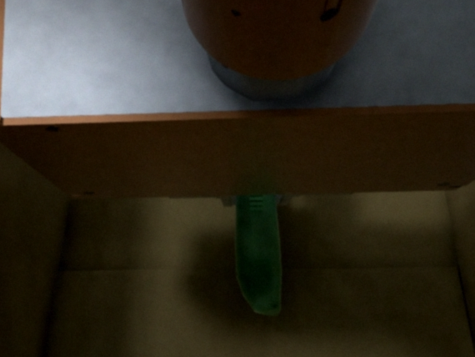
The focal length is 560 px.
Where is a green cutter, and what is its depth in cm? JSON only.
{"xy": [265, 275], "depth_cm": 27.3}
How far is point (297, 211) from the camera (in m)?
0.34
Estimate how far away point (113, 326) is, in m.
0.30
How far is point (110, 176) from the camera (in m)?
0.20
